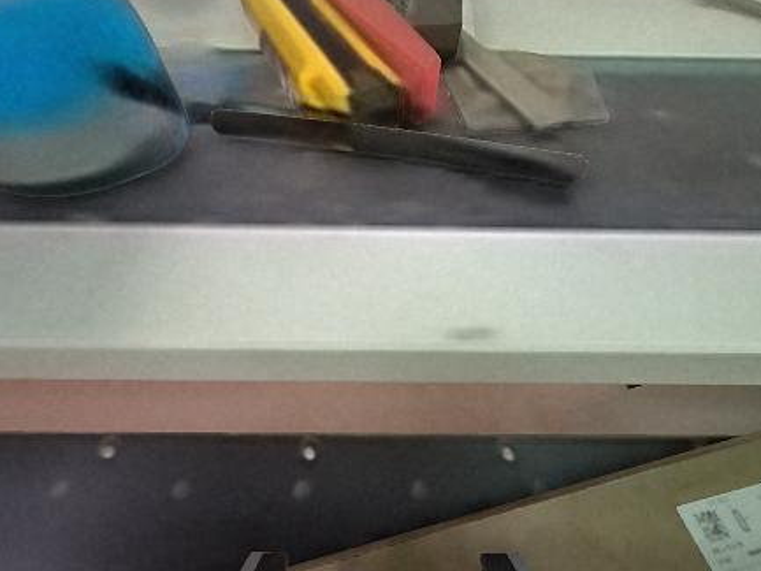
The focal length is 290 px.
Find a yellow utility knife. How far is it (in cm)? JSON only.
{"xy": [320, 55], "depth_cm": 10.9}
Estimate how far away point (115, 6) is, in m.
0.08
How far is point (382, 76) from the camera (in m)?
0.10
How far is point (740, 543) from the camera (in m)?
0.15
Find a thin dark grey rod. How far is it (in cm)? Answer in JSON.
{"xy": [524, 157], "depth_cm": 9.4}
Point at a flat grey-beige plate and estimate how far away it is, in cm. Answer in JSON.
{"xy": [570, 101], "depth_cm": 12.1}
